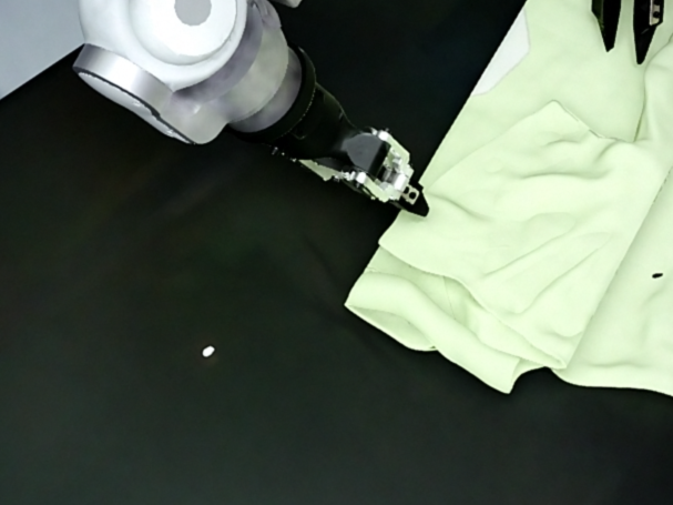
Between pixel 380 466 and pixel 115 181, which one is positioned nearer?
pixel 380 466

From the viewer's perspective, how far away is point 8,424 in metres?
1.259

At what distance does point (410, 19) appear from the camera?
4.671 feet

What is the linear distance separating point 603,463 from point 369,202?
0.254 m

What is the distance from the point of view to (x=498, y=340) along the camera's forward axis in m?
1.277

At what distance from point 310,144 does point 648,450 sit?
0.322 m

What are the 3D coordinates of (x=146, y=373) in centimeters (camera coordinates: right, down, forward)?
(-13.1, 8.4, 128.0)

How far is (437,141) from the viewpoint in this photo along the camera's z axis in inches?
54.15

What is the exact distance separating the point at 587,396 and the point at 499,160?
18.8 cm

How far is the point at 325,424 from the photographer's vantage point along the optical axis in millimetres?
1270

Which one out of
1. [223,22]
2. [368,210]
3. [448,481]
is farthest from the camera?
[368,210]

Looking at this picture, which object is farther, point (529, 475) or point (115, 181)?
point (115, 181)

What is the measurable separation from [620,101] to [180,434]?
416 millimetres

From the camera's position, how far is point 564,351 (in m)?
1.269

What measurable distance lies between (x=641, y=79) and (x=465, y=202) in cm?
17.8

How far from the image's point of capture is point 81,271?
51.71 inches

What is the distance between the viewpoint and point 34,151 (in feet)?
4.448

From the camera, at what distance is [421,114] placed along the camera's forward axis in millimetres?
1385

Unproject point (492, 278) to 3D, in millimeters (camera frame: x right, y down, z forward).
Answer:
(109, 18, 1295)

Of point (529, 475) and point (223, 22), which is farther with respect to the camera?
point (529, 475)

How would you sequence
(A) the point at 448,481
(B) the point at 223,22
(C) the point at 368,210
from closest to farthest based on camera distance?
(B) the point at 223,22 → (A) the point at 448,481 → (C) the point at 368,210

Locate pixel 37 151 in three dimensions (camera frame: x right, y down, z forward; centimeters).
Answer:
(-22.0, -7.4, 135.6)

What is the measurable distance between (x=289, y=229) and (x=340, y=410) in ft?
0.474
